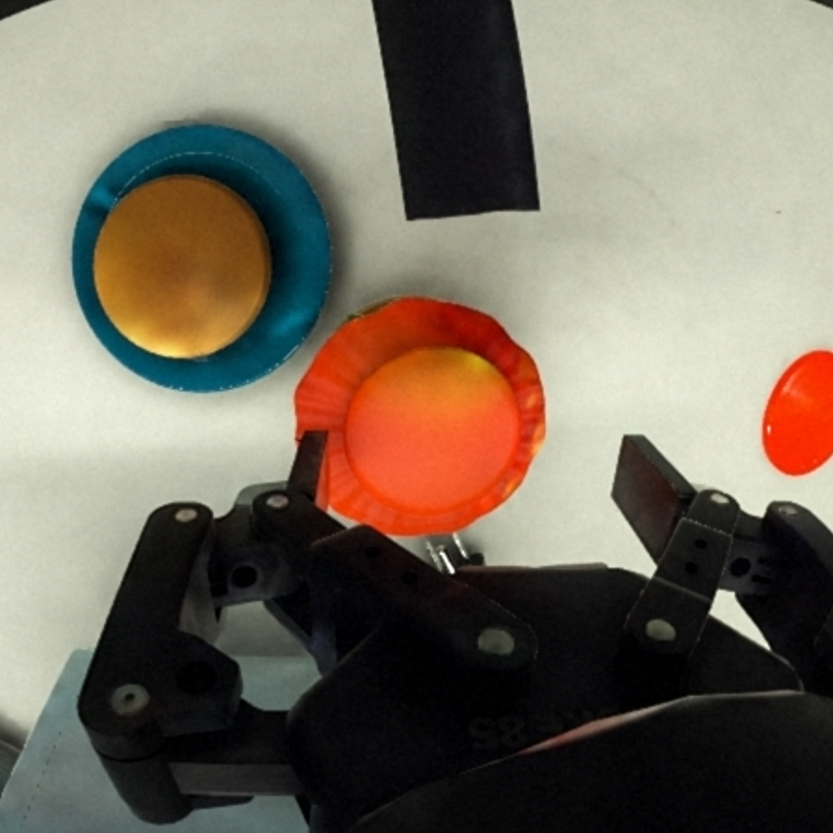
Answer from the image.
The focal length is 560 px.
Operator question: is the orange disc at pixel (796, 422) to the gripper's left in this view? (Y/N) N
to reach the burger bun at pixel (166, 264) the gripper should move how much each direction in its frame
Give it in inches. Left by 4.0 in, up by 2.0 in, forward by 1.1 in
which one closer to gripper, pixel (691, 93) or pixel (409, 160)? Pixel (409, 160)
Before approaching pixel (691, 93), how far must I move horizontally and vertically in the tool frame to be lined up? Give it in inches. Right by 3.7 in, up by 5.0 in
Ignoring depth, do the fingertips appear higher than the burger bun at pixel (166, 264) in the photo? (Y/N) N
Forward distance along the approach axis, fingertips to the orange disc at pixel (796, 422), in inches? 2.1 in
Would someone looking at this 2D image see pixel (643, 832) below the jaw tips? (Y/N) Y
